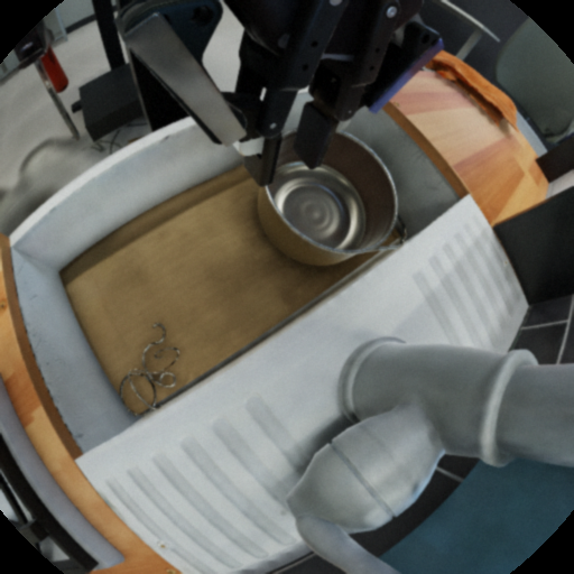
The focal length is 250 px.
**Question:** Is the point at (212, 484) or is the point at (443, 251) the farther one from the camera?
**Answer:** The point at (443, 251)

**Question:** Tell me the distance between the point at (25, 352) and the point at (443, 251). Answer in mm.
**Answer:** 264 mm

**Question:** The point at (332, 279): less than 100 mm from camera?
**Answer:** No

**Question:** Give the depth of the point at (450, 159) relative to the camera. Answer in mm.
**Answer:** 164 mm

